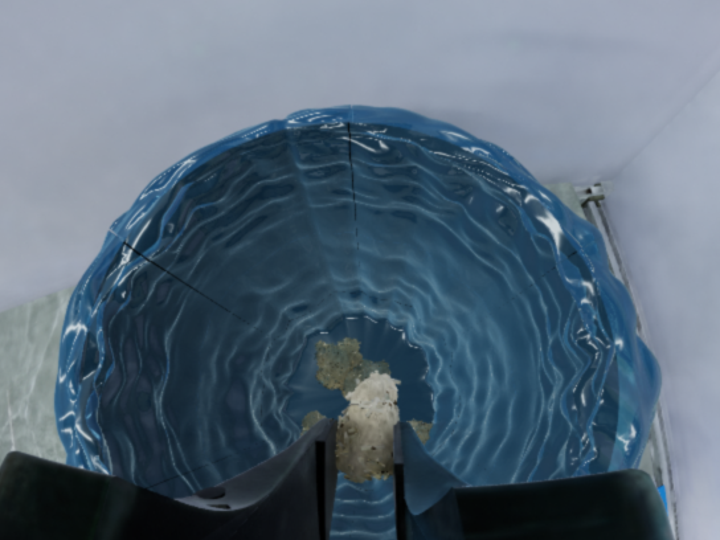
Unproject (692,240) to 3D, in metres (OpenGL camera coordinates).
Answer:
(0.369, 0.044, -0.338)

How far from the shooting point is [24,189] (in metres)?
0.255

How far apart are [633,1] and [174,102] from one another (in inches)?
12.66

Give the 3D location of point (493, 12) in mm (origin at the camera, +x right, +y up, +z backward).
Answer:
(79, 167, -210)

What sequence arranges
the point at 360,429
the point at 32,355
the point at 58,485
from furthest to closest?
the point at 32,355 → the point at 360,429 → the point at 58,485

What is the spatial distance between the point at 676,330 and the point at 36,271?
794mm

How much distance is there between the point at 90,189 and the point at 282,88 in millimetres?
191

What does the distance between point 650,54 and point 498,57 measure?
0.467ft

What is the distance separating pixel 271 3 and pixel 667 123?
422 mm

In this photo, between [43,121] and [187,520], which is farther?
[43,121]

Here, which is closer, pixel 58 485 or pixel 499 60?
pixel 58 485

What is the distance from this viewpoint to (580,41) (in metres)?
0.233

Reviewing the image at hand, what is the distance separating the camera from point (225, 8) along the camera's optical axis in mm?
181

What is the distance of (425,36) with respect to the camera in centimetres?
22.8

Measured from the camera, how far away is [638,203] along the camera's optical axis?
0.427 m

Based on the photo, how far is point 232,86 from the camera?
0.790 ft

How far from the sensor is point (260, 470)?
0.082 m

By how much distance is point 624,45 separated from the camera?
0.233 meters

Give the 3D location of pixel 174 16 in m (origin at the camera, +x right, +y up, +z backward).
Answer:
(-0.105, 0.140, -0.175)

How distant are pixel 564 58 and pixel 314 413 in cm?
37.7

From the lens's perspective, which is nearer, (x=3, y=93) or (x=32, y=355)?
(x=3, y=93)

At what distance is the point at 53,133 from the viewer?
0.715ft

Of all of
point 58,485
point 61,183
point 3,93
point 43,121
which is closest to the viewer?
point 58,485
